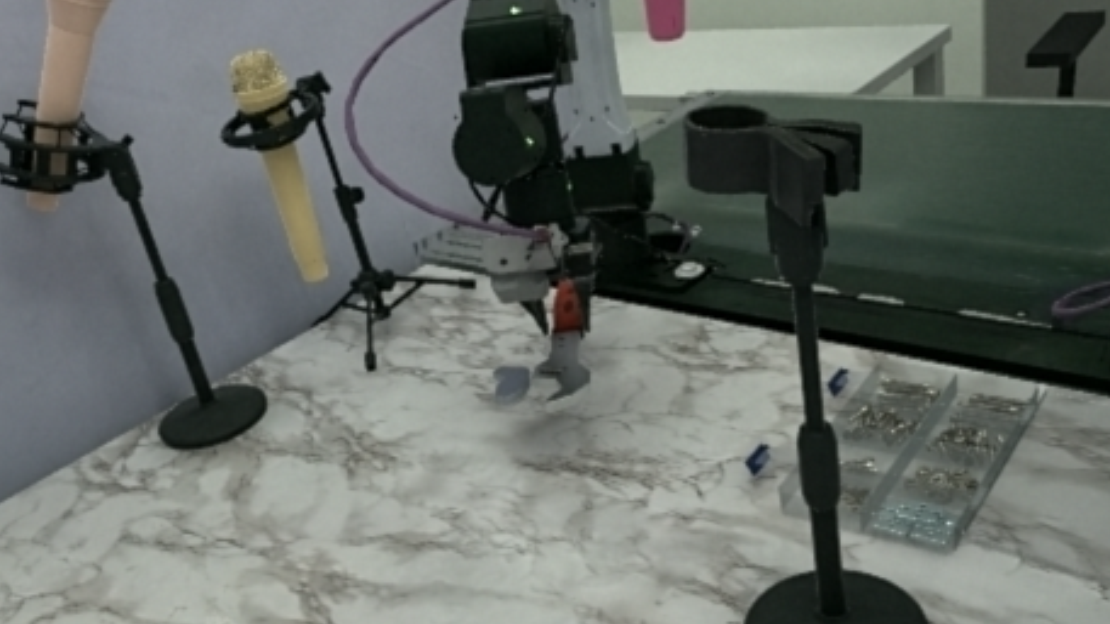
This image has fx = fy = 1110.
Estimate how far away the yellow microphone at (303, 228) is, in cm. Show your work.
Actual size ≈ 14.1 cm
Edge pixels: (277, 148), (320, 280)
Size in the image = √((320 − 277)² + (280 − 148)²) = 139 px
Distance from the camera = focal length × actual size / size in the image = 1110 × 14.1 / 139 = 112.6 cm
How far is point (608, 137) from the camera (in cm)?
112.4
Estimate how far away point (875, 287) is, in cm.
108.1
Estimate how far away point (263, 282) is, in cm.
125.2
